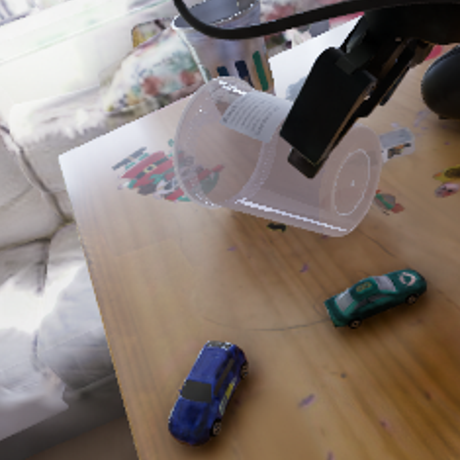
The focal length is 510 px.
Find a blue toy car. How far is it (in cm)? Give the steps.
Position in the image: (206, 414)
Edge pixels: (183, 443), (232, 342)
Apparent size = sqrt((232 - 183)**2 + (443 - 342)**2) = 112 px
Real size ~ 6.7 cm
Distance from the camera = focal length * real size / apparent size = 510 * 6.7 / 112 = 30.5 cm
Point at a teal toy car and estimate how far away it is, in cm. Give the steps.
Position in the image: (392, 286)
Edge pixels: (329, 316), (422, 276)
Apparent size = sqrt((422 - 329)**2 + (316 - 276)**2) = 101 px
Real size ~ 7.0 cm
Distance from the camera = focal length * real size / apparent size = 510 * 7.0 / 101 = 35.3 cm
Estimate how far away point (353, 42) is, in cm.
25.5
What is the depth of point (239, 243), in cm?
44.5
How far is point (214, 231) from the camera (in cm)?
46.7
